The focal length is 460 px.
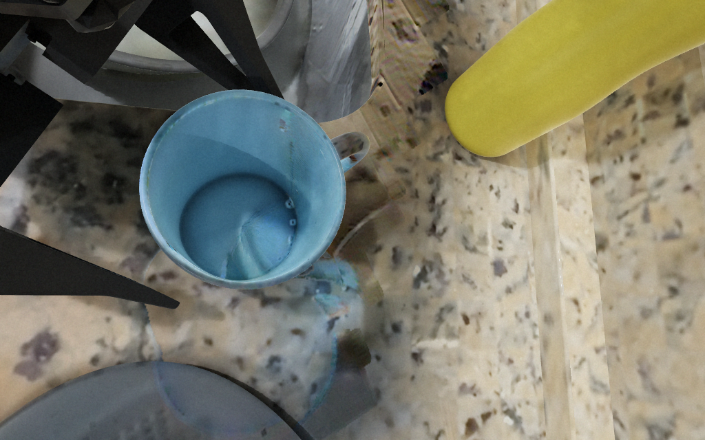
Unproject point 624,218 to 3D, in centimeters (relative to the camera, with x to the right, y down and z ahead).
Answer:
(16.2, -0.1, 27.5)

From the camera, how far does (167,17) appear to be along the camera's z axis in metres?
0.196

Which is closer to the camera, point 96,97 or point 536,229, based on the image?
point 536,229

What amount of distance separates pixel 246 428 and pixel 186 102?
294 mm

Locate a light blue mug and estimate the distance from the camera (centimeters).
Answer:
(235, 168), 24.2 centimeters

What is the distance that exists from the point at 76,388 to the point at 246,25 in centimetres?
17.1

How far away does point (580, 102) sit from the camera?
22.8 centimetres

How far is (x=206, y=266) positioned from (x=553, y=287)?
205 mm

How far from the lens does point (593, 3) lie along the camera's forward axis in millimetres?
192

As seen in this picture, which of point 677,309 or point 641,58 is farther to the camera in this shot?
point 677,309

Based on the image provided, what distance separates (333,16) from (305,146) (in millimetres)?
274

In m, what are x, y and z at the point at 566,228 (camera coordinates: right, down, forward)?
(0.134, 0.005, 0.289)

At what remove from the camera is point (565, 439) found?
266mm

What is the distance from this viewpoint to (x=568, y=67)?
0.699 ft

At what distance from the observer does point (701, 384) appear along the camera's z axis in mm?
226

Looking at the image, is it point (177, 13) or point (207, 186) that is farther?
point (207, 186)

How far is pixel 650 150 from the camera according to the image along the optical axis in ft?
0.858

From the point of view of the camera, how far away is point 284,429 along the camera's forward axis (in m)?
0.219
